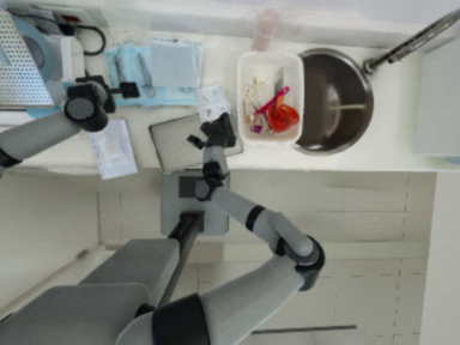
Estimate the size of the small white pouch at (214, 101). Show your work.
Physical span ≈ 9.9 cm
Edge pixels: (197, 106), (227, 98)
Apparent span = √((227 − 197)² + (106 − 98)²) = 31 px
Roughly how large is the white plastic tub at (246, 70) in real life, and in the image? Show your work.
Physical span ≈ 30.0 cm
Edge pixels: (270, 52), (270, 144)
Apparent span = 144 − 52 = 92 px
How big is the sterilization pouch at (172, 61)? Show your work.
Physical span ≈ 16.0 cm
Edge pixels: (151, 60), (201, 63)
Apparent span = √((201 − 151)² + (63 − 60)²) = 50 px
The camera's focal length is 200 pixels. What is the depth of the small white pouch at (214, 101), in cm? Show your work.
Depth = focal length × physical span ÷ apparent span = 200 × 9.9 ÷ 31 = 63.9 cm
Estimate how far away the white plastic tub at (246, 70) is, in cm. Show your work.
Depth = focal length × physical span ÷ apparent span = 200 × 30.0 ÷ 92 = 65.2 cm
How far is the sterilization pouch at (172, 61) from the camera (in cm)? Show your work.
Depth = focal length × physical span ÷ apparent span = 200 × 16.0 ÷ 50 = 64.0 cm
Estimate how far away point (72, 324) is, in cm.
30.4
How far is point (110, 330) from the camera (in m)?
0.30
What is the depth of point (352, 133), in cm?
80.8
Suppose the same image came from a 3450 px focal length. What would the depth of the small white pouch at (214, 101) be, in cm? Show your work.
Depth = focal length × physical span ÷ apparent span = 3450 × 9.9 ÷ 31 = 1101.8 cm
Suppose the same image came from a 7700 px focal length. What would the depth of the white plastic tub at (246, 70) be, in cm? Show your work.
Depth = focal length × physical span ÷ apparent span = 7700 × 30.0 ÷ 92 = 2510.9 cm
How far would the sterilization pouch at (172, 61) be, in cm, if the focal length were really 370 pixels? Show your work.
Depth = focal length × physical span ÷ apparent span = 370 × 16.0 ÷ 50 = 118.4 cm
